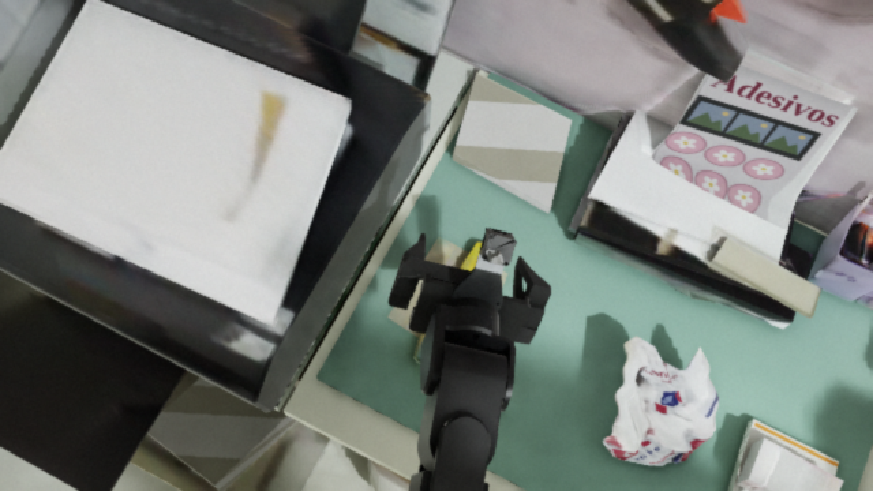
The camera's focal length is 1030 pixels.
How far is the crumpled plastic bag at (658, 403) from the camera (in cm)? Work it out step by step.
Real size: about 11.4 cm
Opposite edges: (615, 395), (716, 415)
Size in the image = sqrt((716 - 615)^2 + (415 - 395)^2) = 103 px
Distance = focal length * real size / size in the image = 1030 * 11.4 / 103 = 114.0 cm
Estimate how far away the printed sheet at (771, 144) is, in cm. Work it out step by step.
Real size: about 15.3 cm
Opposite edges: (691, 98), (815, 170)
Size in the image = sqrt((815 - 691)^2 + (170 - 98)^2) = 143 px
Distance = focal length * real size / size in the image = 1030 * 15.3 / 143 = 110.2 cm
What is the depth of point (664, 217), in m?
1.171
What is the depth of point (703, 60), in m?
1.006
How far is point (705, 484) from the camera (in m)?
1.131
